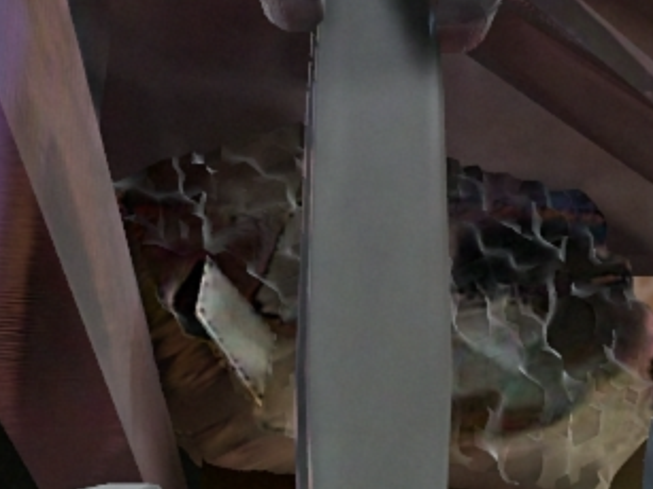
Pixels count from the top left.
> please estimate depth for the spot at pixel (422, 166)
Close to 90mm.
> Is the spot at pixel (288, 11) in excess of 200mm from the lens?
No.
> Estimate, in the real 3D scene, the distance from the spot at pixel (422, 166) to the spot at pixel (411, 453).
Straight line: 18mm.
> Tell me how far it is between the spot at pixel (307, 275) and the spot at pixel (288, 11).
Estimated: 15mm.
